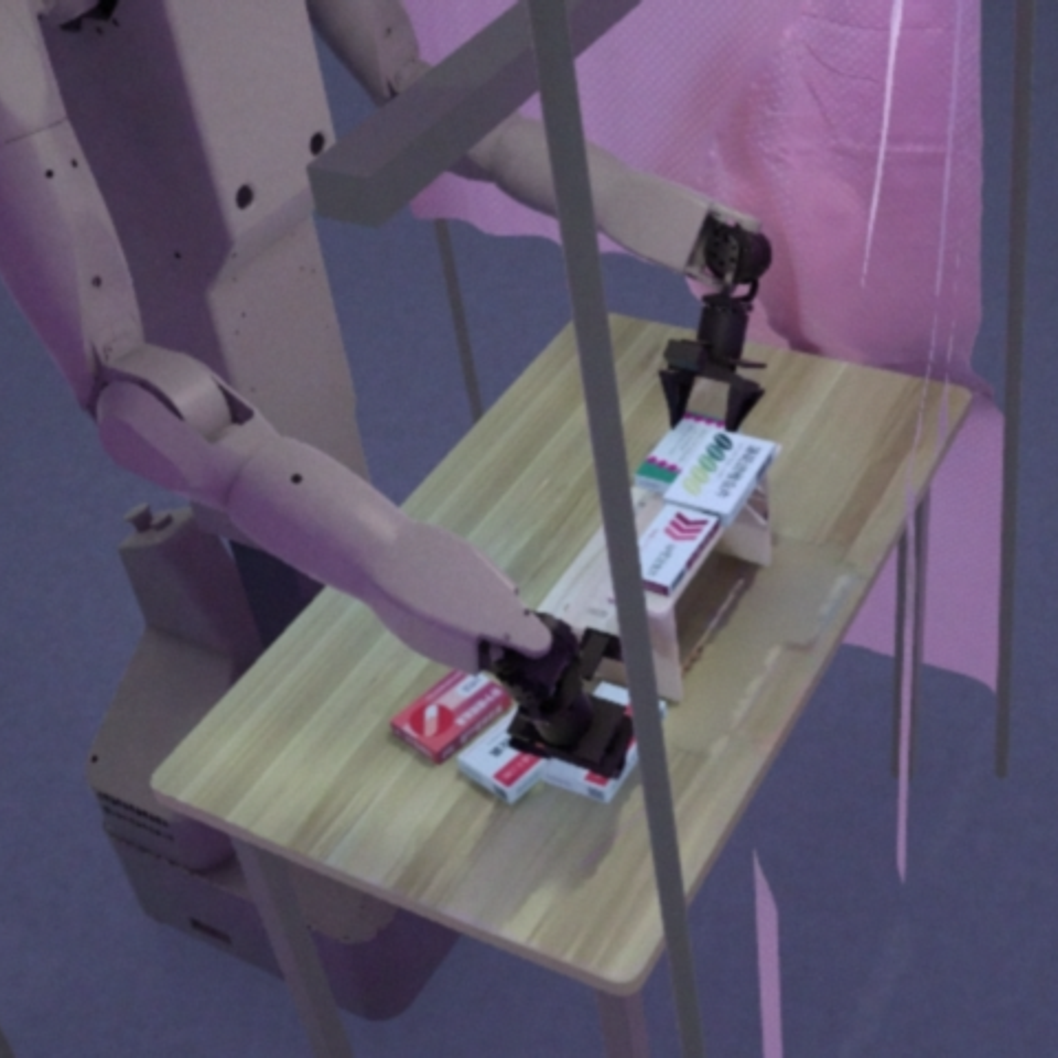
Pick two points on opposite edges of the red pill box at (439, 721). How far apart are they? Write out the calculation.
Real size ≈ 11.6 cm
Edge pixels: (410, 747), (491, 679)
Size in pixels = √((491 - 410)² + (747 - 679)²) = 106 px
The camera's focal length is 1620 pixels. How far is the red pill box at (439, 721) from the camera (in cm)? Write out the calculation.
Depth = focal length × real size / size in pixels = 1620 × 11.6 / 106 = 177.3 cm
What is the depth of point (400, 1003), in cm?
227.8
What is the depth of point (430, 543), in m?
1.474
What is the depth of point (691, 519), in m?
1.737
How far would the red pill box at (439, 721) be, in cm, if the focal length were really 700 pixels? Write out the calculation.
Depth = focal length × real size / size in pixels = 700 × 11.6 / 106 = 76.6 cm
